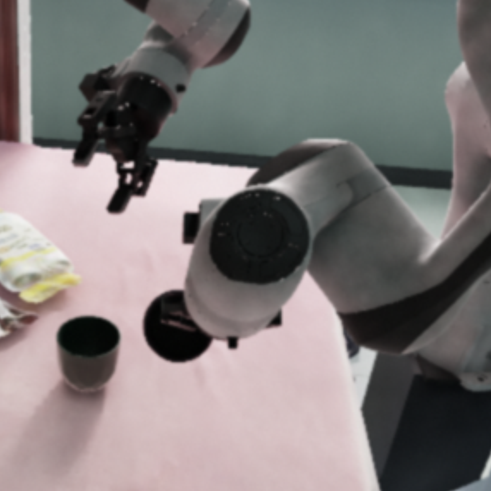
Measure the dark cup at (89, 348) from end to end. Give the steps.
True span ≈ 9.2 cm
Edge pixels: (89, 316), (89, 391)
Apparent span = 391 − 316 = 75 px
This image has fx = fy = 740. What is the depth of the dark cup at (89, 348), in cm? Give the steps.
Distance = focal length × true span / apparent span = 740 × 9.2 / 75 = 90.8 cm
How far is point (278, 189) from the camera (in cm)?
53.4
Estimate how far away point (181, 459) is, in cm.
81.9
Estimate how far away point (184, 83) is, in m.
0.989
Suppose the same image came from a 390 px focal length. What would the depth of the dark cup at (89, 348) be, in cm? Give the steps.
Distance = focal length × true span / apparent span = 390 × 9.2 / 75 = 47.8 cm
